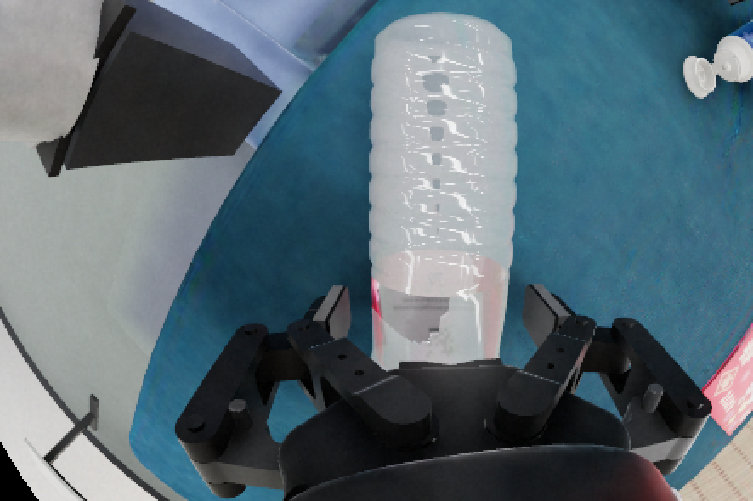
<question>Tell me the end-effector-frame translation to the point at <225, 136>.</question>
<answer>Shift 297 millimeters to the left, 108 millimeters up and 289 millimeters forward.</answer>
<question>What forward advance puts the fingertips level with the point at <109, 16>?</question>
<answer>Around 12 millimeters forward.</answer>
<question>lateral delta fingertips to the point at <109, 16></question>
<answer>Something like 243 millimeters to the left.</answer>
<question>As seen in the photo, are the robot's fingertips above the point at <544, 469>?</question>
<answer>Yes.</answer>
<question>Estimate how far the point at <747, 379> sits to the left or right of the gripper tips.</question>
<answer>Approximately 385 millimeters to the right.</answer>
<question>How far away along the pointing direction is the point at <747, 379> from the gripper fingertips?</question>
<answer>20 millimeters more.</answer>
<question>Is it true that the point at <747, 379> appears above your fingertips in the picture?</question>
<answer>No.</answer>
